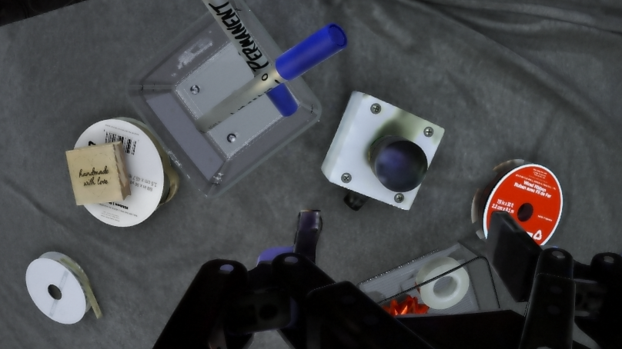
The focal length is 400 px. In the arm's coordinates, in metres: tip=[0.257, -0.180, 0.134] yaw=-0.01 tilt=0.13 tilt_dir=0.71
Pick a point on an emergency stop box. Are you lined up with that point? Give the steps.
Emergency stop box: at (401, 144)
Where the gripper would land: (357, 162)
Error right in the picture ≈ 0.021 m
Error up in the picture ≈ 0.022 m
Picture right, in the arm's axes = (cos(yaw), sin(yaw)) = (cos(-0.01), sin(-0.01)) = (1.000, -0.010)
Picture up, in the arm's axes = (-sin(yaw), cos(yaw)) = (0.010, 1.000)
Move = error right × picture right + error up × picture up = 0.021 × (1.000, -0.010) + 0.022 × (0.010, 1.000) = (0.021, 0.022) m
New position = tip + move = (0.257, -0.180) + (0.021, 0.022) = (0.278, -0.158) m
Length of the move = √(0.021² + 0.022²) = 0.030 m
Lined up (within 0.02 m)? 0.030 ≥ 0.02, so no
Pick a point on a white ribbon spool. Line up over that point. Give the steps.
White ribbon spool: at (78, 289)
Where the gripper would land: (357, 162)
Error right in the picture ≈ -0.280 m
Error up in the picture ≈ -0.145 m
Picture right, in the arm's axes = (cos(yaw), sin(yaw)) = (cos(-0.01), sin(-0.01)) = (1.000, -0.010)
Picture up, in the arm's axes = (-sin(yaw), cos(yaw)) = (0.010, 1.000)
Move = error right × picture right + error up × picture up = -0.280 × (1.000, -0.010) + (-0.145) × (0.010, 1.000) = (-0.281, -0.142) m
New position = tip + move = (0.257, -0.180) + (-0.281, -0.142) = (-0.024, -0.322) m
Length of the move = √((-0.281)² + (-0.142)²) = 0.315 m
Lined up before the move (within 0.02 m)? 0.315 ≥ 0.02, so no
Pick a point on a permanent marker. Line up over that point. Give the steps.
Permanent marker: at (245, 41)
Where the gripper would land: (357, 162)
Error right in the picture ≈ -0.081 m
Error up in the picture ≈ 0.086 m
Picture right, in the arm's axes = (cos(yaw), sin(yaw)) = (cos(-0.01), sin(-0.01)) = (1.000, -0.010)
Picture up, in the arm's axes = (-sin(yaw), cos(yaw)) = (0.010, 1.000)
Move = error right × picture right + error up × picture up = -0.081 × (1.000, -0.010) + 0.086 × (0.010, 1.000) = (-0.080, 0.087) m
New position = tip + move = (0.257, -0.180) + (-0.080, 0.087) = (0.177, -0.093) m
Length of the move = √((-0.080)² + 0.087²) = 0.118 m
Lined up before the move (within 0.02 m)? 0.118 ≥ 0.02, so no
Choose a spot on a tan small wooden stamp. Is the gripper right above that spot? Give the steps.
Tan small wooden stamp: at (88, 167)
Where the gripper would land: (357, 162)
Error right in the picture ≈ -0.229 m
Error up in the picture ≈ -0.009 m
Picture right, in the arm's axes = (cos(yaw), sin(yaw)) = (cos(-0.01), sin(-0.01)) = (1.000, -0.010)
Picture up, in the arm's axes = (-sin(yaw), cos(yaw)) = (0.010, 1.000)
Move = error right × picture right + error up × picture up = -0.229 × (1.000, -0.010) + (-0.009) × (0.010, 1.000) = (-0.229, -0.007) m
New position = tip + move = (0.257, -0.180) + (-0.229, -0.007) = (0.028, -0.187) m
Length of the move = √((-0.229)² + (-0.007)²) = 0.229 m
Lined up (within 0.02 m)? 0.229 ≥ 0.02, so no
